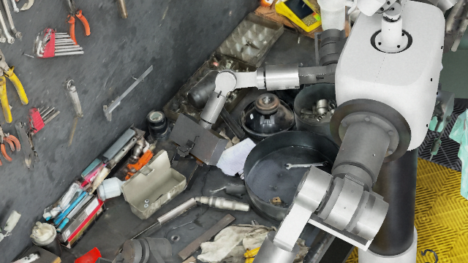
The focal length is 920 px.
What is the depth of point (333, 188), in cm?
181.7
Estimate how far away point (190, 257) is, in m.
2.458
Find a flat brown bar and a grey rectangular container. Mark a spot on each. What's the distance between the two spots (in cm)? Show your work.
Flat brown bar: pixel (223, 223), depth ≈ 254.3 cm
Grey rectangular container: pixel (167, 177), depth ≈ 268.0 cm
Offset in the image plane ≈ 20.3 cm
Depth offset = 268.0 - 254.3 = 13.7 cm
Total distance = √(offset in the image plane² + depth offset²) = √(20.3² + 13.7²) = 24.5 cm
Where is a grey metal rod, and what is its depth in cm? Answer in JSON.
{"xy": [184, 206], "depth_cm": 258.4}
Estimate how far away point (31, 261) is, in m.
2.438
